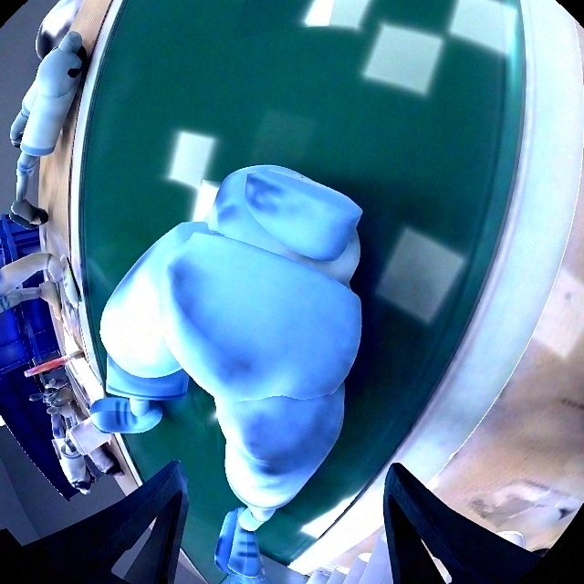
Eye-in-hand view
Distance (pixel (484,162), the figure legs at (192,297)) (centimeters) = 13
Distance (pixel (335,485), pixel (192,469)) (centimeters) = 23
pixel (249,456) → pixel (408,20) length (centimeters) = 22
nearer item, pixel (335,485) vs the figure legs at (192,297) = figure legs at (192,297)
